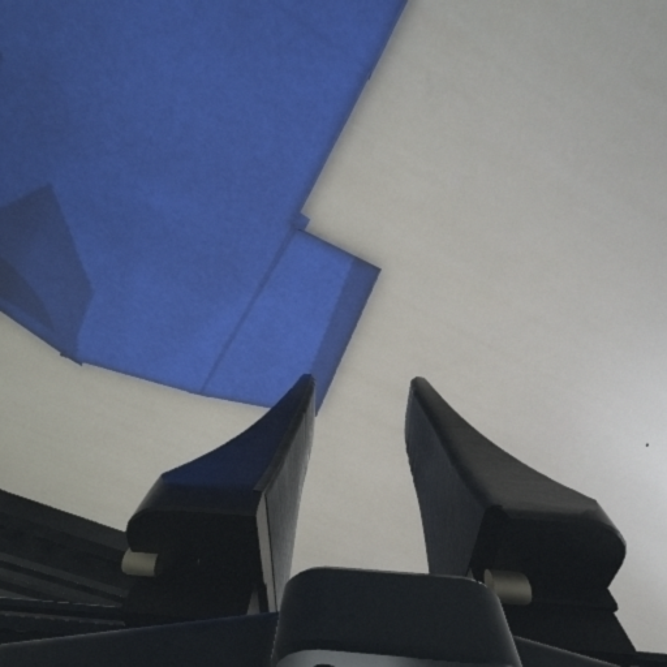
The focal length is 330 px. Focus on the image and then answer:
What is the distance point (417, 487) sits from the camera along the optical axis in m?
0.105

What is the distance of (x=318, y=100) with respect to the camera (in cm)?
14.9

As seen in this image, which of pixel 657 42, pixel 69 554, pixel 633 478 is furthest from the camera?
pixel 69 554

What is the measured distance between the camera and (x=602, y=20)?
143 mm

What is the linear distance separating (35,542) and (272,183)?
38.2 cm

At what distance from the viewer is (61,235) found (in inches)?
6.68

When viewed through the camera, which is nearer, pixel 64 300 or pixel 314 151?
pixel 314 151

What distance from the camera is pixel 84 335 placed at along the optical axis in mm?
188

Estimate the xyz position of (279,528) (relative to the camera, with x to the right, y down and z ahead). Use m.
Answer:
(-0.011, 0.041, 0.070)

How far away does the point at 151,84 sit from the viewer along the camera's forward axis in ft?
0.484

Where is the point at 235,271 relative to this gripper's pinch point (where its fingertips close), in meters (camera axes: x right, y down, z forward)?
(-0.063, -0.057, 0.049)

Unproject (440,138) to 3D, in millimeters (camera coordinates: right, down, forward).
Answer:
(51, -92, 158)

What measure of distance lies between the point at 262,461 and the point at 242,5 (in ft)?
0.584

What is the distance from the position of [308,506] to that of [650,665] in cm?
20.4

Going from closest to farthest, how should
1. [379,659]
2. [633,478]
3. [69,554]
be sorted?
[379,659] < [633,478] < [69,554]

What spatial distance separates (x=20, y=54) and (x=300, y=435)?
203 millimetres

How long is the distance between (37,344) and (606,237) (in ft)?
1.053

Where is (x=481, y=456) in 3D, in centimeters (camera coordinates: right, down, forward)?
(3.4, 2.8, 7.6)

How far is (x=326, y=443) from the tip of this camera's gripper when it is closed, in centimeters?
10.4

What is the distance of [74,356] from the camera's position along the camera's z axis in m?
0.193

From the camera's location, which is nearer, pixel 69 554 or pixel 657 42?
pixel 657 42

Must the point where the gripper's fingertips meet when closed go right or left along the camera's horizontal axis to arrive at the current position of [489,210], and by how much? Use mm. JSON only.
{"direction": "right", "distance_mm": 68}

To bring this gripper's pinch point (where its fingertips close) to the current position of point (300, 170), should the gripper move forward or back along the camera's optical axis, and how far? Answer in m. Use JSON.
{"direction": "forward", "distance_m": 0.032}

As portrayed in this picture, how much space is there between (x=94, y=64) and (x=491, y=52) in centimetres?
17.4

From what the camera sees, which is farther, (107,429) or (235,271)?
(107,429)

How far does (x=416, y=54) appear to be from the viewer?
14.7 centimetres

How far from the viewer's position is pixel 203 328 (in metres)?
0.186
